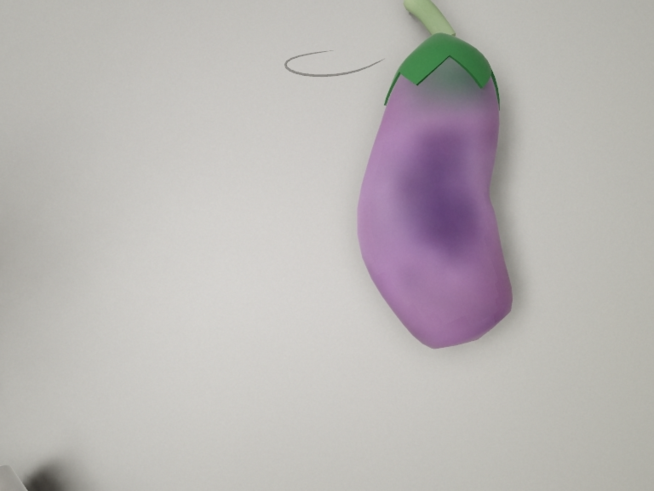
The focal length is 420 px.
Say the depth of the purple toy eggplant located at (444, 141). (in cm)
11.4 cm.
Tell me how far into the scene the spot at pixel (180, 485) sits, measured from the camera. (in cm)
14.1 cm.
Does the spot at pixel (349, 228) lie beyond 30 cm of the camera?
No.
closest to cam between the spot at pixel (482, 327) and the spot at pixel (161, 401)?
The spot at pixel (482, 327).
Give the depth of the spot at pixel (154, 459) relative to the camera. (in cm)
14.3 cm.
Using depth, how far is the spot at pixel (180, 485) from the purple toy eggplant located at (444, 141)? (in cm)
14.0 cm.
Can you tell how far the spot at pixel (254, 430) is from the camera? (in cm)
14.0 cm.
